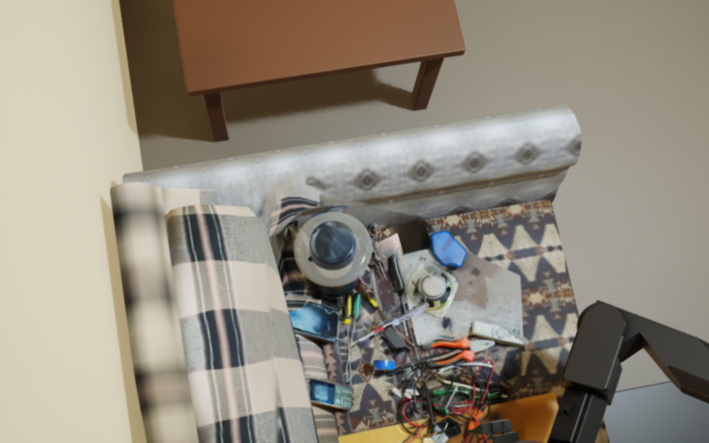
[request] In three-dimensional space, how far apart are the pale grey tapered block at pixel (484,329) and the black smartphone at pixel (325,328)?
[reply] approximately 35 cm
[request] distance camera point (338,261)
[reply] approximately 196 cm
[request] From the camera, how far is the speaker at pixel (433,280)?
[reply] approximately 215 cm
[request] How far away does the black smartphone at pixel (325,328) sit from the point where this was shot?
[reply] approximately 211 cm
